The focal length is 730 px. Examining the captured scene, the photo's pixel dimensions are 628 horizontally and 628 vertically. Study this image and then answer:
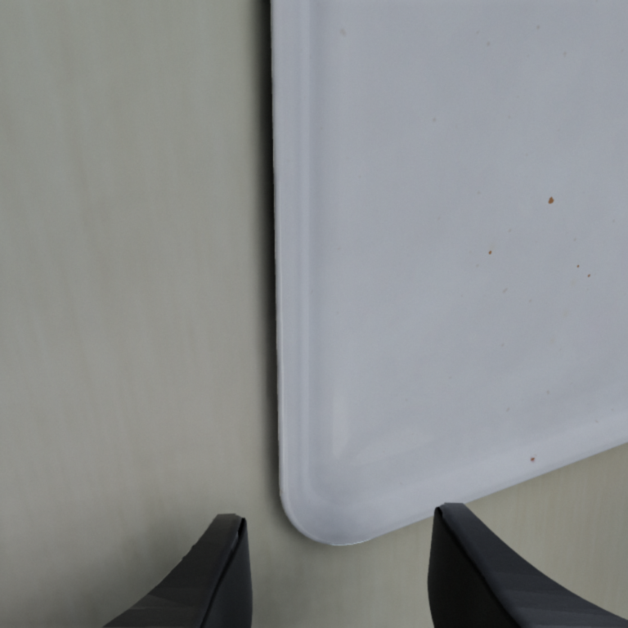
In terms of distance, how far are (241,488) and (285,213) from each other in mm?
88

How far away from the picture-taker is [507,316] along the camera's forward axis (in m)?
0.237

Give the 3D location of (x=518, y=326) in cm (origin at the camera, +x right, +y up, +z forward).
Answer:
(6.8, -0.4, 24.1)

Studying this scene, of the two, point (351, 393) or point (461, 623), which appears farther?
point (351, 393)

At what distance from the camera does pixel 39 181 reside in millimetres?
158

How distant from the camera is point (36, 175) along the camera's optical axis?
0.515 ft

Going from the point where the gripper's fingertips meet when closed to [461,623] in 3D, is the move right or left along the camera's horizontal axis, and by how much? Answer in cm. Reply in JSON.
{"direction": "right", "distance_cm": 2.2}

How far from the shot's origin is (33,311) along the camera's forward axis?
0.550 feet

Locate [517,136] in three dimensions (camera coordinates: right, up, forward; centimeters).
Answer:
(5.9, 5.1, 21.0)

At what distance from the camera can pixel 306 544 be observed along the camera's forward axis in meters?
0.239

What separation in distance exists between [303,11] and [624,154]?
0.127 meters

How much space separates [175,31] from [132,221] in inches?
1.71

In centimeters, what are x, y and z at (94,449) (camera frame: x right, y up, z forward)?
(-5.7, -3.5, 18.9)

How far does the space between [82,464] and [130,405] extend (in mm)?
20

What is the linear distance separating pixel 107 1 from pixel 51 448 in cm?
10.6

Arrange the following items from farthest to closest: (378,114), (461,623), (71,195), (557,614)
(378,114) > (71,195) > (461,623) > (557,614)

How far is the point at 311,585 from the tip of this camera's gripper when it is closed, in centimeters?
9.1

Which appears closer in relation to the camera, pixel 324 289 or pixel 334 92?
pixel 334 92

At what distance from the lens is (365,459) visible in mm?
233

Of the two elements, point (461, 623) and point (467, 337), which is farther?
point (467, 337)

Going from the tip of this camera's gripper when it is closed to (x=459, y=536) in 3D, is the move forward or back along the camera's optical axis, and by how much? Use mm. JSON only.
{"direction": "back", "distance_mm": 20}

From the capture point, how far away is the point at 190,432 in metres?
0.201

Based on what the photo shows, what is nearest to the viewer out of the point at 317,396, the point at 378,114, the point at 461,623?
the point at 461,623

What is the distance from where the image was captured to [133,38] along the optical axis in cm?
15.6

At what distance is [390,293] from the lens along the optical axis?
0.691ft

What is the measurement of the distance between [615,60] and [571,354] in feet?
0.327

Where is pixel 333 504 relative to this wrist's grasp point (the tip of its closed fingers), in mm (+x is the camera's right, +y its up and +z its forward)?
(0, -4, 62)
